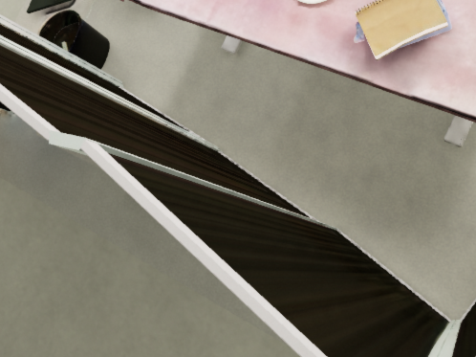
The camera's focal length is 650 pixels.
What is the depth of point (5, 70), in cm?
115.0
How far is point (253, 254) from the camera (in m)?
1.00
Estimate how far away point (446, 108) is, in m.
1.74
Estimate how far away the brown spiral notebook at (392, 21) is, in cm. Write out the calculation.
True size: about 20.5 cm
Edge pixels: (365, 34), (436, 0)
Size in the image = sqrt((436 - 365)^2 + (34 - 0)^2) = 79 px
Distance from the camera = focal length * true size / size in the image = 650 * 20.5 / 79 = 168.7 cm
